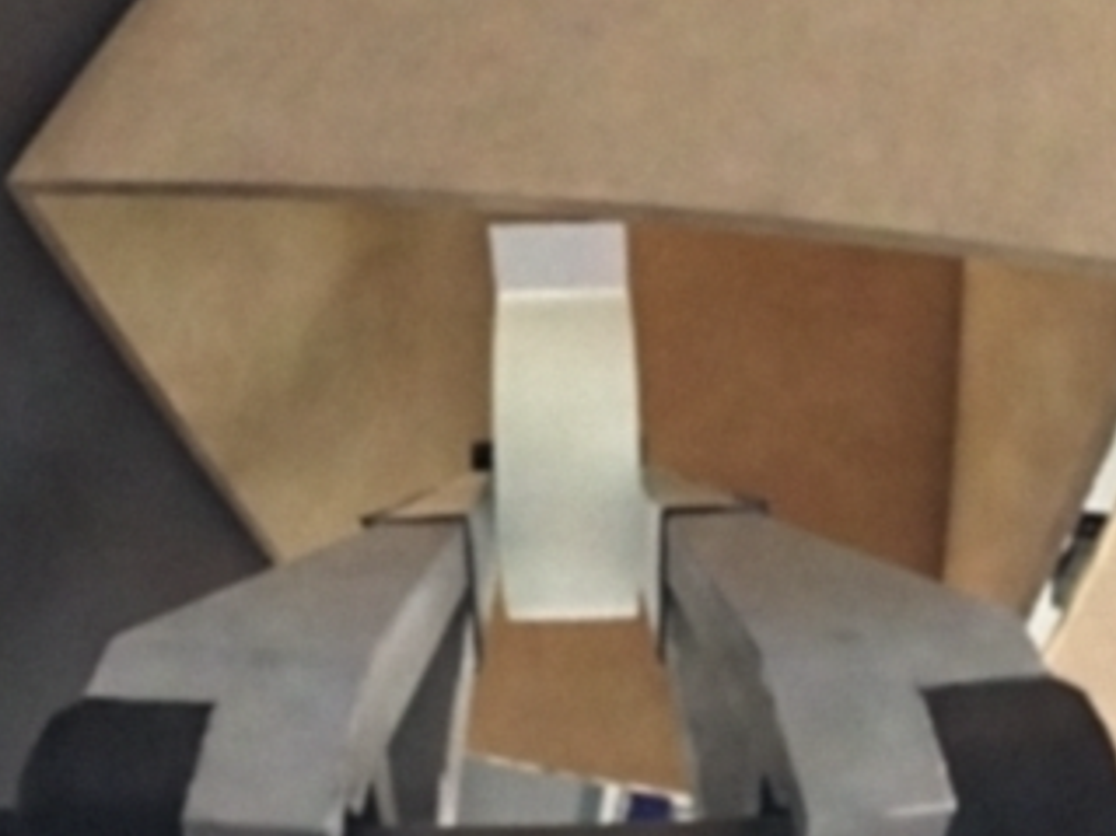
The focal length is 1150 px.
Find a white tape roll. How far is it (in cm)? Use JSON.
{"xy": [575, 362], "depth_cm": 15.4}
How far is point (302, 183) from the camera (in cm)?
10.8
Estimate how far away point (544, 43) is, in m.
0.11
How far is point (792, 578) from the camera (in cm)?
10.8
